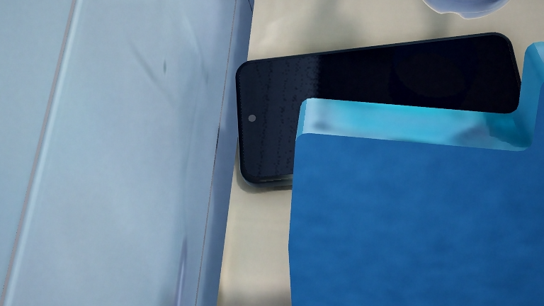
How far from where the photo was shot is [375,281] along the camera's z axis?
18.3 centimetres

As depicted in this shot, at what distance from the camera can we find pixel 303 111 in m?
0.16

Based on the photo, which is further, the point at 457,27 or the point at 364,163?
the point at 457,27

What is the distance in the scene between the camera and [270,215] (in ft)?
1.02

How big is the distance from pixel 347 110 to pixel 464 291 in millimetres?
75

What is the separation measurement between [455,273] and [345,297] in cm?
3.8

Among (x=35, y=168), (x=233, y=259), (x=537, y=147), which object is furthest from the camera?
(x=233, y=259)

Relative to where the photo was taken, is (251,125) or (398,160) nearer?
(398,160)

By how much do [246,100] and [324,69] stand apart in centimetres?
4.9

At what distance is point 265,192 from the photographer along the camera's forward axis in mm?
316

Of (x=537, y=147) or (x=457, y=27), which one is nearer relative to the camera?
(x=537, y=147)

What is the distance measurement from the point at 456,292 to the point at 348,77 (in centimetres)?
16.4

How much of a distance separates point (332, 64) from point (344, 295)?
0.547 feet

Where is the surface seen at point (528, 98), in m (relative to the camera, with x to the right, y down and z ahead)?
(0.065, -0.014, 0.142)

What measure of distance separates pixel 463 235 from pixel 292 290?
6.1 centimetres

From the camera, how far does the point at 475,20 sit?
1.103 ft

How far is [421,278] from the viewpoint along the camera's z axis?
0.18m

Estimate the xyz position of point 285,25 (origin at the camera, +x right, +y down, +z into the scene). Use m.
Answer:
(0.008, -0.080, 0.350)

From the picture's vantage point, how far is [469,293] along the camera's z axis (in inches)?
7.13

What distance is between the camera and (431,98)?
30.9 centimetres

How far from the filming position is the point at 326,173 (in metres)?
0.15

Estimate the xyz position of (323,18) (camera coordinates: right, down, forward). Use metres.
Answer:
(0.032, -0.084, 0.348)

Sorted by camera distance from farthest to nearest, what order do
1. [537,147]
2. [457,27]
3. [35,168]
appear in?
[457,27] > [35,168] > [537,147]
